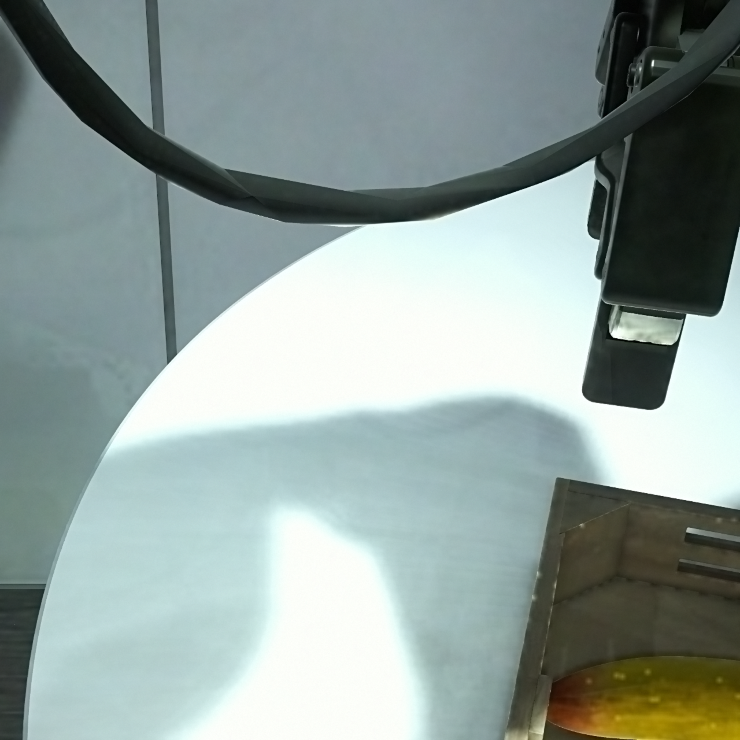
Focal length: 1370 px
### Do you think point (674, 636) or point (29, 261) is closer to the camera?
Point (674, 636).

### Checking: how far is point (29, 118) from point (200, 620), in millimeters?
785 millimetres.

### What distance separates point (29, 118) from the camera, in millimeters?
1295 millimetres.

